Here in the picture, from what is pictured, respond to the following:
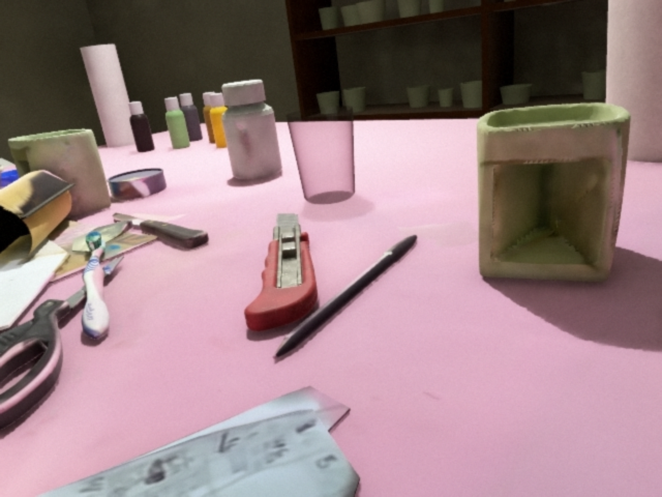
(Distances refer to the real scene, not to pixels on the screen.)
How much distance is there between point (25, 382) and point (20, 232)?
0.330 m

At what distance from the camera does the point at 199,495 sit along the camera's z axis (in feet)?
0.593

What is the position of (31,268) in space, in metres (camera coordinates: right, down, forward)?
(-0.245, 0.017, 0.418)

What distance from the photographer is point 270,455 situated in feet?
0.639

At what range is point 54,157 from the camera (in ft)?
1.810

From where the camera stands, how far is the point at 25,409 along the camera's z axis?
0.240 m

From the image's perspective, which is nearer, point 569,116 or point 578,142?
point 578,142

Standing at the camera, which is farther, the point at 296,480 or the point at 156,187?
the point at 156,187

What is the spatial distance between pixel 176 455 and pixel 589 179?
0.254 m

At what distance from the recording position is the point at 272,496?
176 millimetres

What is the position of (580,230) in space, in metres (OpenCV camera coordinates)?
(0.148, -0.011, 0.302)

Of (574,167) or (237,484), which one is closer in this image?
(237,484)

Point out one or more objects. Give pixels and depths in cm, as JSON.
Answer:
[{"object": "pale green container", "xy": [535, 221], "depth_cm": 34.6}, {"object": "translucent cup", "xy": [308, 129], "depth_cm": 47.5}, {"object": "yellow sandpaper roll", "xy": [30, 210], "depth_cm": 44.9}, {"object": "red utility knife", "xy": [286, 275], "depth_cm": 33.1}]

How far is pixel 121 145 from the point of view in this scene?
110.7cm

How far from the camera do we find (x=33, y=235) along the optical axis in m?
0.442

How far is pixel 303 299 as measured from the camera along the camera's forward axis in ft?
0.962

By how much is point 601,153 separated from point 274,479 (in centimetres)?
22.0

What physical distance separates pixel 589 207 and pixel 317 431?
0.200 meters
